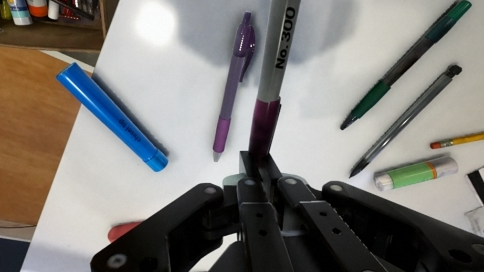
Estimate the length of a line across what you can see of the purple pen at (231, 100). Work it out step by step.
Real size ≈ 13.5 cm
Edges: (218, 160), (251, 13)
Size in pixels = √((251 - 218)² + (160 - 13)²) = 151 px
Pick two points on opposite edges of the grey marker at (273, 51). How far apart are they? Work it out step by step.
Real size ≈ 1.1 cm
Edges: (264, 50), (289, 55)
Size in pixels = √((289 - 264)² + (55 - 50)²) = 25 px
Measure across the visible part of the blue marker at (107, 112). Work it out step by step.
Real size ≈ 10.1 cm
Edges: (64, 68), (152, 157)
Size in pixels = √((152 - 64)² + (157 - 68)²) = 125 px
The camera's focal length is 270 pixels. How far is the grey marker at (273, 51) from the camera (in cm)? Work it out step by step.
Depth = focal length · real size / size in pixels = 270 · 1.1 / 25 = 11.9 cm
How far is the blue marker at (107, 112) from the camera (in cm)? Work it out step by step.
Depth = focal length · real size / size in pixels = 270 · 10.1 / 125 = 21.8 cm
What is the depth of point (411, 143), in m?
0.29
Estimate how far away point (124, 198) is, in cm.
30.3
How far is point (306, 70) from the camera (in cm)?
23.4
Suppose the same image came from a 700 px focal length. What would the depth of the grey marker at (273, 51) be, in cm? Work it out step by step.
Depth = focal length · real size / size in pixels = 700 · 1.1 / 25 = 30.8 cm
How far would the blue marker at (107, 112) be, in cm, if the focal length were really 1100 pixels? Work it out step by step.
Depth = focal length · real size / size in pixels = 1100 · 10.1 / 125 = 88.9 cm
